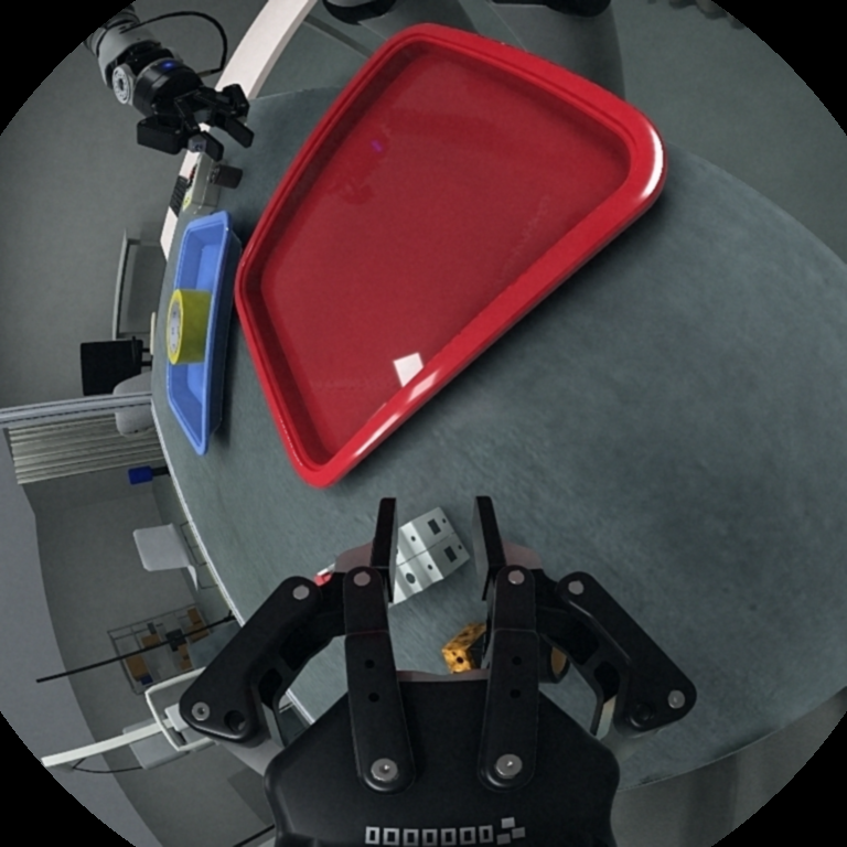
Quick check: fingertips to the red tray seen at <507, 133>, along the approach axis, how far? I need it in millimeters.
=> 103 mm.
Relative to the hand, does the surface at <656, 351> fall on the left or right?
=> Right.
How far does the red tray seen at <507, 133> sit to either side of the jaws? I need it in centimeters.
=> Right 4.3 cm.
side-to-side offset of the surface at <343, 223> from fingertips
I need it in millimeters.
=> Left 67 mm.
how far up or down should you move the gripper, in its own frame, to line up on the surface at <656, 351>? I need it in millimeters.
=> Up 66 mm.
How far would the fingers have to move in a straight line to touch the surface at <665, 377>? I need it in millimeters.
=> 117 mm.
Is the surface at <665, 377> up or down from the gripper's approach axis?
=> Up.
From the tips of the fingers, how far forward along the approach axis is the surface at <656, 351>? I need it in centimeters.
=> 2.1 cm.
